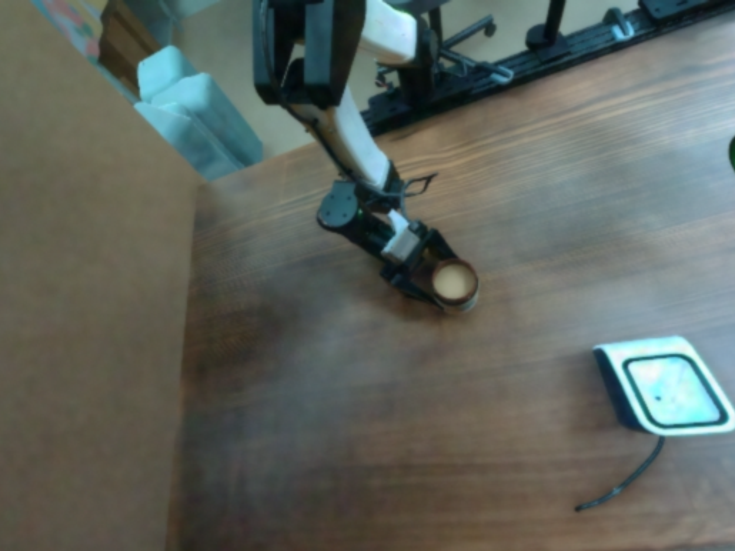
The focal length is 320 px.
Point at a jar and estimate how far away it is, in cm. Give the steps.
Location: (445, 289)
Endpoints: (455, 258), (455, 313)
Size in pixels = 313 - 258 = 55 px
Physical size ≈ 8.0 cm
Depth = focal length × physical size / size in pixels = 320 × 8.0 / 55 = 46.5 cm
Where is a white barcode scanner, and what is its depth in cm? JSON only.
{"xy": [674, 401], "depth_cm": 37.7}
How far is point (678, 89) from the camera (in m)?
0.534
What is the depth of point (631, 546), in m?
0.383
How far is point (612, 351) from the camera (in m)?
0.396
